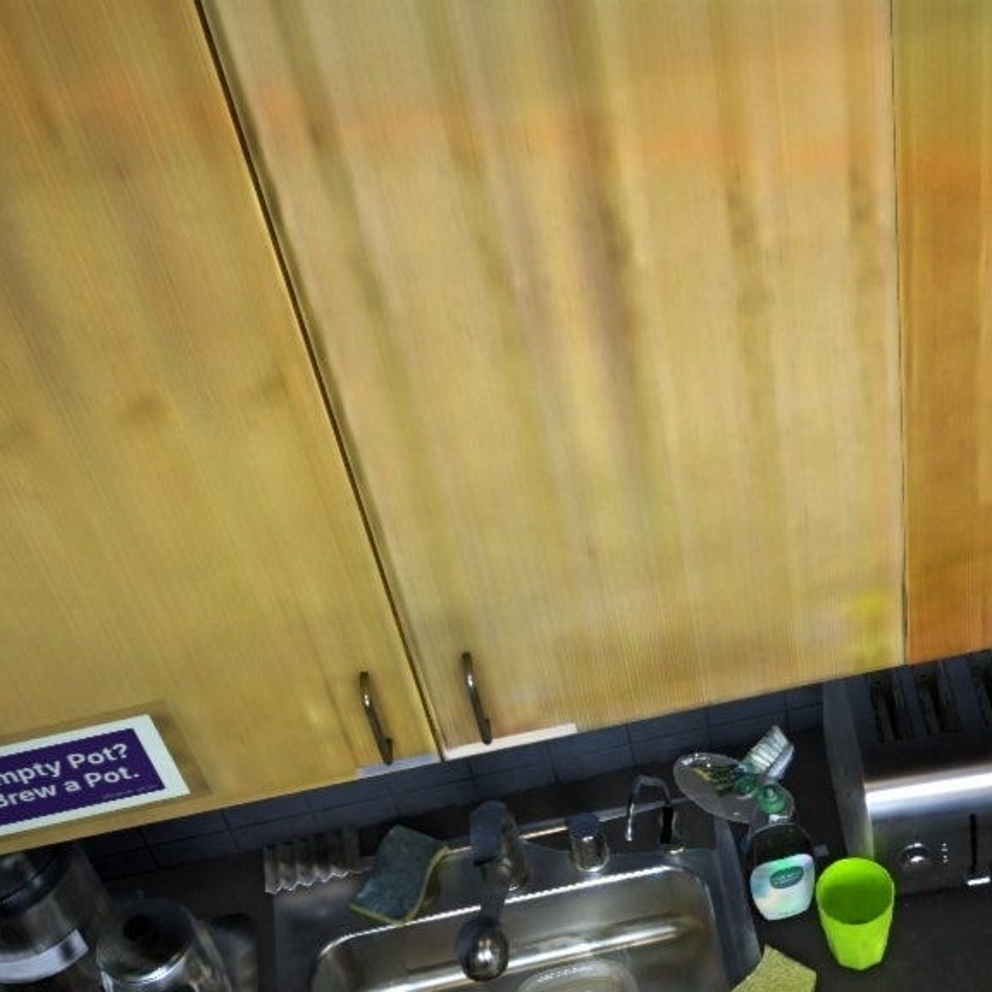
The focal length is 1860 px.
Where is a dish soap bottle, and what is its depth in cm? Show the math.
Location: (793, 858)
Endpoints: (742, 859), (816, 859)
Span in pixels = 816 − 742 = 74 px
Real span ≈ 8.4 cm
Distance from the camera = focal length × real span / span in pixels = 1860 × 8.4 / 74 = 211.1 cm
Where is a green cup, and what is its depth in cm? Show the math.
Location: (848, 927)
Endpoints: (854, 857), (854, 967)
Span in pixels = 967 − 857 = 110 px
Real span ≈ 12.8 cm
Distance from the camera = focal length × real span / span in pixels = 1860 × 12.8 / 110 = 216.4 cm
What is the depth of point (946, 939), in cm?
213.0
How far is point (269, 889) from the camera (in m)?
2.228
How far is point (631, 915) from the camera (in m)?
2.274
